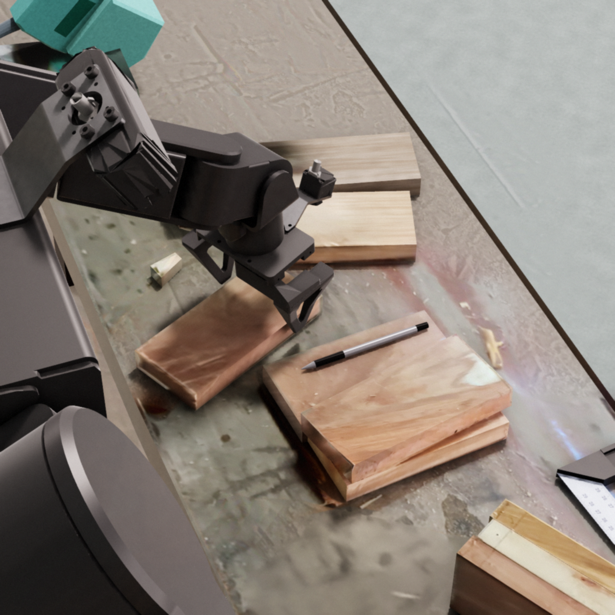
Input: Next: point (194, 119) or the pinkish brown block at (376, 415), which is closer to the camera?
Output: the pinkish brown block at (376, 415)
Input: which is nearer, point (391, 135) or point (435, 507)
Output: point (435, 507)
Input: closer to camera: point (439, 6) or the pale wood scrap at (163, 267)?
Output: the pale wood scrap at (163, 267)
Input: Judge whether the reddish block at (194, 370) lies more than 0.63 m away from the camera.
Output: yes
Input: What's the distance from my viewpoint to point (404, 135) (m)? Round it.
Output: 1.7 m
Input: Is distance camera to point (493, 243) smaller than 0.74 m?
Output: no
